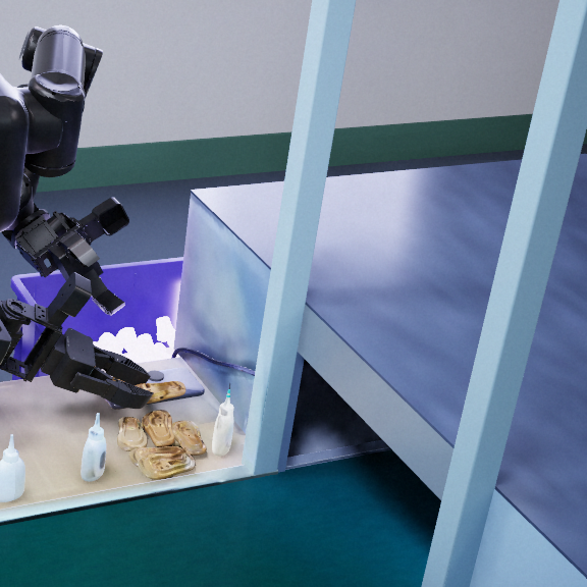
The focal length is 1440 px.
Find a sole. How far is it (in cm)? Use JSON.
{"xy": [173, 387], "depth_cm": 216.6}
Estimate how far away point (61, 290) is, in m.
2.07
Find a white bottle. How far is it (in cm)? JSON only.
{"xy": [92, 449], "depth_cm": 200.8}
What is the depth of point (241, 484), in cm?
207.3
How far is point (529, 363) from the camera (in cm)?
189.0
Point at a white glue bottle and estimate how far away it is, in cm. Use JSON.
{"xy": [219, 447], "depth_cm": 211.4}
